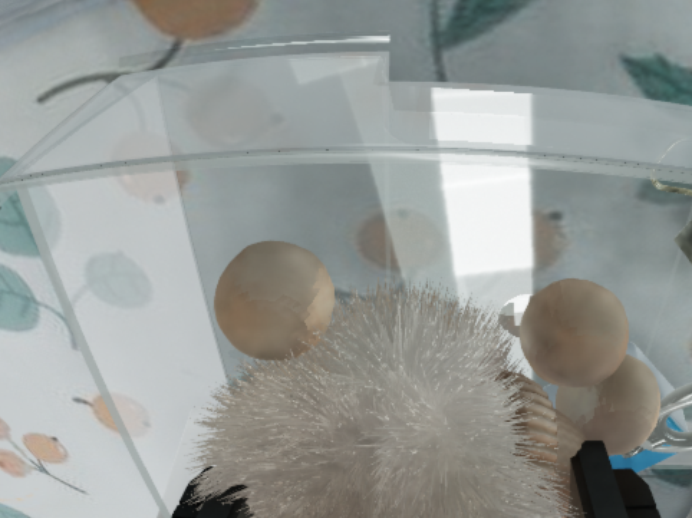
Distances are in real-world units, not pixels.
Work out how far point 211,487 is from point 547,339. I'd say 5.8 cm.
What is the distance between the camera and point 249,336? Its depth is about 9.4 cm.
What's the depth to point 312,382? The camera is 9.2 cm from point 312,382.
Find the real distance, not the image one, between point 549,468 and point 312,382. I'd say 3.9 cm.
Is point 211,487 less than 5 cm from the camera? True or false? false
